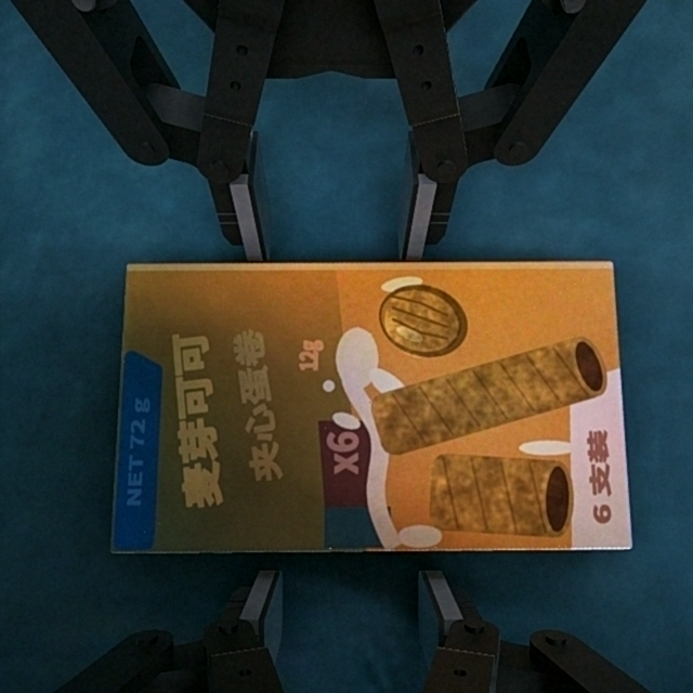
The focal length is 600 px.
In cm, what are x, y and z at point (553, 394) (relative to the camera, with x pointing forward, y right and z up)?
(18.0, 6.2, -1.4)

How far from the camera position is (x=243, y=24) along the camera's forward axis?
12.3cm

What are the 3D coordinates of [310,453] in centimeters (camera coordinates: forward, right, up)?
(17.8, -1.1, -3.1)

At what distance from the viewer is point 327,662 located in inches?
7.66

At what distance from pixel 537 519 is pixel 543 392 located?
1.45 inches

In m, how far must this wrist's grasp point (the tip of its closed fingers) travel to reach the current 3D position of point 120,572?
0.08

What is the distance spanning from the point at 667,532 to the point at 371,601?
100 mm

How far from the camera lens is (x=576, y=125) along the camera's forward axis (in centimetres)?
22.1

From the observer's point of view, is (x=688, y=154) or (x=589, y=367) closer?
(x=589, y=367)

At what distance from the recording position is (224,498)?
0.18 meters

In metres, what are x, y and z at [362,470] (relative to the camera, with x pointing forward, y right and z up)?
(0.177, 0.005, -0.036)

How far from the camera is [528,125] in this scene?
5.96 inches

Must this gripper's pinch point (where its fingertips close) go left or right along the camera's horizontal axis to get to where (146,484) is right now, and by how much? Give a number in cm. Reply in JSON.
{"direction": "left", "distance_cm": 6.0}

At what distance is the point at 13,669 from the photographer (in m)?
0.20

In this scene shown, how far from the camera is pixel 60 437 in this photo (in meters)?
0.21

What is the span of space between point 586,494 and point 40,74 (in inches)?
9.48

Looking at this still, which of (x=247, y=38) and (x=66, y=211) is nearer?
(x=247, y=38)

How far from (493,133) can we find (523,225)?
0.06 meters

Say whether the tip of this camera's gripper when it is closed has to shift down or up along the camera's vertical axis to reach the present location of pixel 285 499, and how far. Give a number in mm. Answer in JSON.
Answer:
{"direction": "up", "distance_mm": 37}

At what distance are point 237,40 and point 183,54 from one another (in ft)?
0.39

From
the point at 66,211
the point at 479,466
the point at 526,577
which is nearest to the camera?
the point at 479,466

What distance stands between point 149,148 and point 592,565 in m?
0.18

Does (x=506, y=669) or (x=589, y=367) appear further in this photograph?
(x=589, y=367)

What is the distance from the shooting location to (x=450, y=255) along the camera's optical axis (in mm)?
214

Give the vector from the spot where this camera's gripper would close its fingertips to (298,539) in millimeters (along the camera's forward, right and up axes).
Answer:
(-14, -15, 26)

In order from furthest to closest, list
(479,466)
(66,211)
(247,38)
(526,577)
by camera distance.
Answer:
(66,211)
(526,577)
(479,466)
(247,38)

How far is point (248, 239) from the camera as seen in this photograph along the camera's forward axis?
19.0cm
